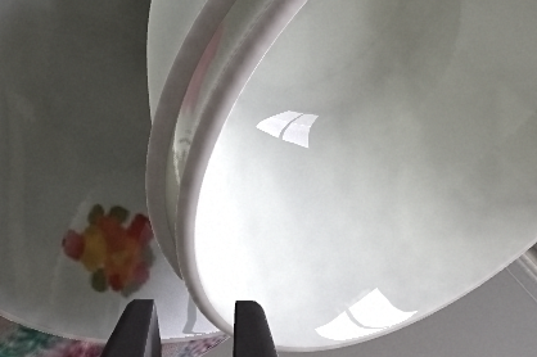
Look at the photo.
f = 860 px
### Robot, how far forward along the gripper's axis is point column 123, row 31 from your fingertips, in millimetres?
The along-axis distance from the fingertips to point column 123, row 31 works out to 77 mm.

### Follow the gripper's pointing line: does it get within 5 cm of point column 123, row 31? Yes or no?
yes

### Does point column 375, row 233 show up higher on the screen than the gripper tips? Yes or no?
Yes.

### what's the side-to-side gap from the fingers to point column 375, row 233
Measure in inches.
The lateral shift required before the jaws line up with point column 375, row 233 is 1.3 in right.

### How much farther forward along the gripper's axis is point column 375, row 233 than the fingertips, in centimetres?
Along the tool axis, point column 375, row 233 sits beyond the tool tip by 5.3 cm.

